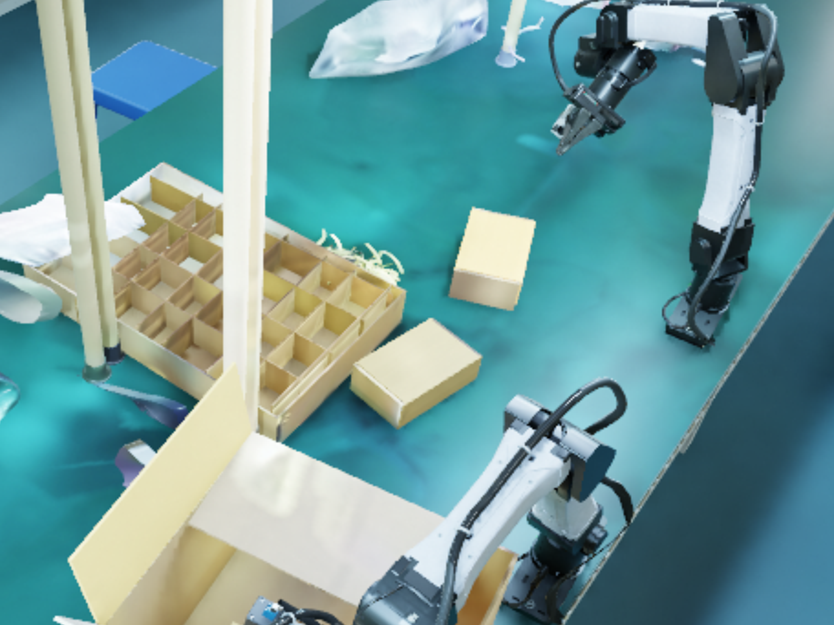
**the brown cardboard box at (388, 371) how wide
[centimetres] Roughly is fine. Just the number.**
12

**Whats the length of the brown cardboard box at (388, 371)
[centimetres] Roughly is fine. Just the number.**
18

